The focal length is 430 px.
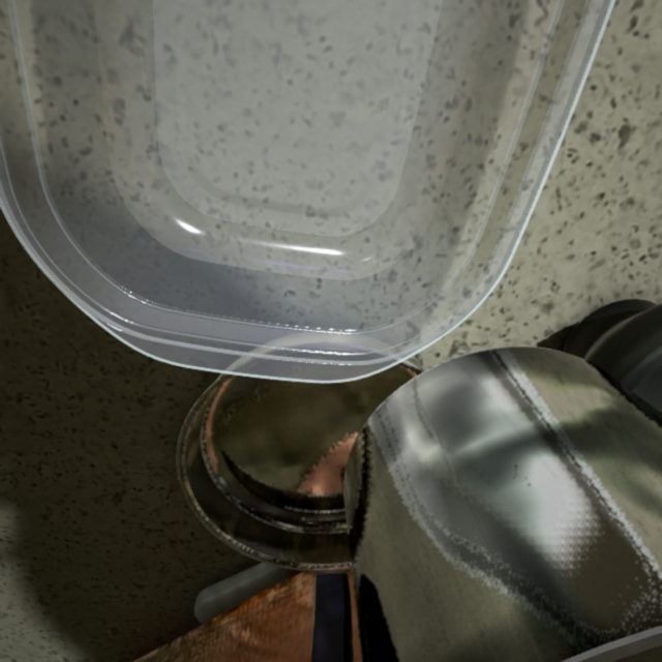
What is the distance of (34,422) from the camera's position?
0.706 feet

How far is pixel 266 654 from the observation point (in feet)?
0.742

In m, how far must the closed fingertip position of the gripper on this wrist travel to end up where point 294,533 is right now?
0.152

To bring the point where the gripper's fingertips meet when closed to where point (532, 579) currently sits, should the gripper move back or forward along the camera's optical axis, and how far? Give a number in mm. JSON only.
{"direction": "back", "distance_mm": 39}

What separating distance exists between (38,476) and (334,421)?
16.1cm

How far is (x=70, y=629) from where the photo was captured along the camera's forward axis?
0.288 metres

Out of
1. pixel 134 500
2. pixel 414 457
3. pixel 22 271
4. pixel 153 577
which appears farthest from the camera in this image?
pixel 153 577

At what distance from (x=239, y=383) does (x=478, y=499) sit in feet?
0.493

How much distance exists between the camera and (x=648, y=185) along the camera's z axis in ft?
0.574

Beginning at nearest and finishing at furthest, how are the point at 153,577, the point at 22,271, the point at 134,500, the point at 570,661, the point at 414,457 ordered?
the point at 570,661 < the point at 414,457 < the point at 22,271 < the point at 134,500 < the point at 153,577

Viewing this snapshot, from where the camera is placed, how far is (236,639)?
24.5 centimetres

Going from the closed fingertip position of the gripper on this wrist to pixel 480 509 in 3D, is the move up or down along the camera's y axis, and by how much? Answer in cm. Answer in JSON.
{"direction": "up", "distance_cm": 3.3}

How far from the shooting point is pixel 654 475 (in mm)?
68

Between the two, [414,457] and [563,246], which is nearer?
[414,457]

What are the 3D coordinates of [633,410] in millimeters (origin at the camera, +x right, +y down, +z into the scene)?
(61, 16, 87)

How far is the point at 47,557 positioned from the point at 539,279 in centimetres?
31.1

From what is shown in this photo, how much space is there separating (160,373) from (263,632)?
0.501 feet

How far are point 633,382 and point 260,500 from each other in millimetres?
187

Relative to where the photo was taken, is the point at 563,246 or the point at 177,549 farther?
the point at 177,549

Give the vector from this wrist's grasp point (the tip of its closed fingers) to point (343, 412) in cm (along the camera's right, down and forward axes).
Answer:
(0.2, -2.3, 11.9)

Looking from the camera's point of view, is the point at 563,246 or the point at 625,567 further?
the point at 563,246

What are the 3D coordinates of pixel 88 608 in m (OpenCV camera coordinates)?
(-0.156, 0.179, 0.279)

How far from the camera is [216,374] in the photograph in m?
0.207

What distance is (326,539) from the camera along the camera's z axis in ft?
0.787

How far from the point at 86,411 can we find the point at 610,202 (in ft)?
0.837

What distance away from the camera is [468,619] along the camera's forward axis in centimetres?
6.1

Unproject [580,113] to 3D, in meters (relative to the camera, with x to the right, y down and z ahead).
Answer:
(0.094, -0.082, 0.163)
